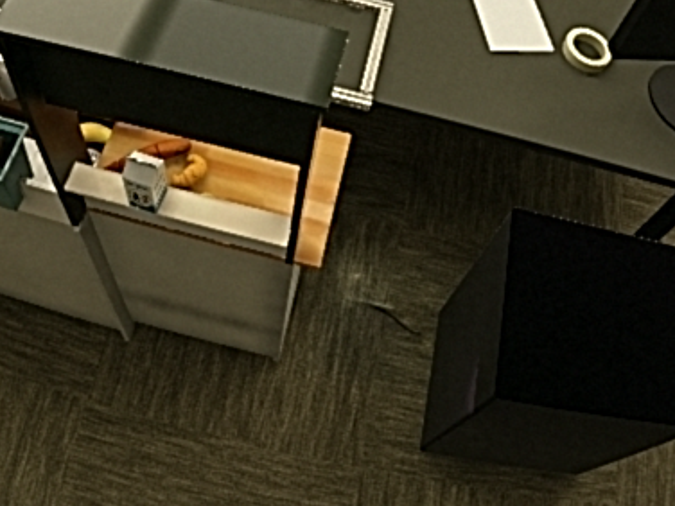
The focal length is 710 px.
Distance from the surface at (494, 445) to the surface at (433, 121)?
About 2.1 ft.
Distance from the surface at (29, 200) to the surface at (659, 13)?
About 3.5 ft.
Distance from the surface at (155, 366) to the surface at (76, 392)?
About 0.6 ft.
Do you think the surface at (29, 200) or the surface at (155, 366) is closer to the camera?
The surface at (29, 200).
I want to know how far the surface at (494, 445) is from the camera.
About 4.4 ft.
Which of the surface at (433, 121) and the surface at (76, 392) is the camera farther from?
The surface at (76, 392).
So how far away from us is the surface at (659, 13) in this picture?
About 3.5 ft.
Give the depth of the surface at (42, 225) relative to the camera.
About 3.5 ft.
